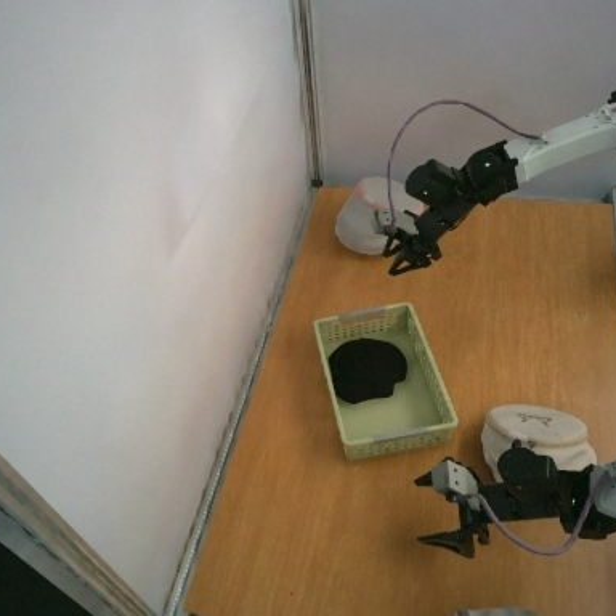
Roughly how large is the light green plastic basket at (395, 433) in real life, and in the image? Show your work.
Actual span ≈ 29.5 cm
Opposite edges: (369, 308), (404, 450)
Apparent span = √((404 - 369)² + (450 - 308)²) = 146 px
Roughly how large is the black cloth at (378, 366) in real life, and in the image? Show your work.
Actual span ≈ 15.5 cm
Opposite edges: (332, 376), (407, 361)
Apparent span = √((407 - 332)² + (376 - 361)²) = 76 px
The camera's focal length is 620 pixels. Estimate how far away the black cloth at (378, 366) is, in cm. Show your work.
Distance = focal length × actual span / apparent span = 620 × 15.5 / 76 = 126.4 cm
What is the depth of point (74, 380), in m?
0.72
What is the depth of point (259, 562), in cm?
107.3
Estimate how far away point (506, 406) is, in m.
1.14
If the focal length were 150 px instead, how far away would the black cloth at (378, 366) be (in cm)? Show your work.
Distance = focal length × actual span / apparent span = 150 × 15.5 / 76 = 30.6 cm
